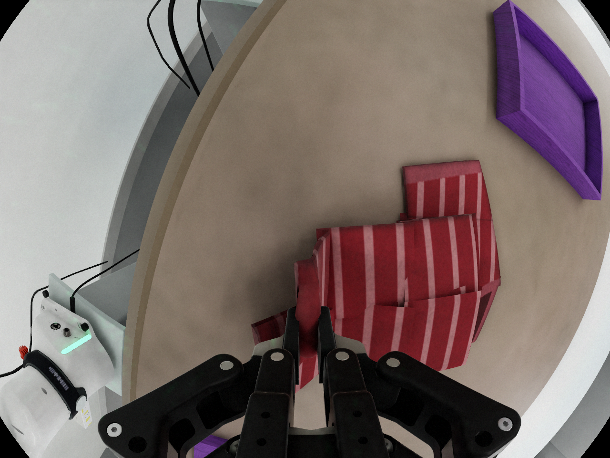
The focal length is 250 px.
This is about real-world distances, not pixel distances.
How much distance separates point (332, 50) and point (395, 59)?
0.067 meters

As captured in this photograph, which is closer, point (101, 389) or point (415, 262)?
point (415, 262)

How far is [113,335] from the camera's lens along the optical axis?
0.332m

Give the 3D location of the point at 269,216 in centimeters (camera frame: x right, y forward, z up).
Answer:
(-3.1, 21.7, 1.1)

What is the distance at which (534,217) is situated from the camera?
233 millimetres

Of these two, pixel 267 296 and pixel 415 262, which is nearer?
pixel 415 262

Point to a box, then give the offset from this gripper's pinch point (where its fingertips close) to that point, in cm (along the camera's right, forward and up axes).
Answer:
[567,132], offset (43.3, 8.8, 20.9)

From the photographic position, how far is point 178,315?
0.737 ft

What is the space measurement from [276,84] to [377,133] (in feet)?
0.344

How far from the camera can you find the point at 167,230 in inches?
8.41

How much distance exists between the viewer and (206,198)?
0.212 meters

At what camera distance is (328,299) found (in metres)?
0.199

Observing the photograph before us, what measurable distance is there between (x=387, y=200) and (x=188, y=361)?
10.81 inches

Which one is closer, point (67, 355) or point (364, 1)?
point (364, 1)

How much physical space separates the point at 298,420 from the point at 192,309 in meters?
0.196

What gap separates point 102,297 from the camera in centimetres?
41.1

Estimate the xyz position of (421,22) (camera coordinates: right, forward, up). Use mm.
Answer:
(138, 196, 244)

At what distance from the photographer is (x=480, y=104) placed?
0.211m
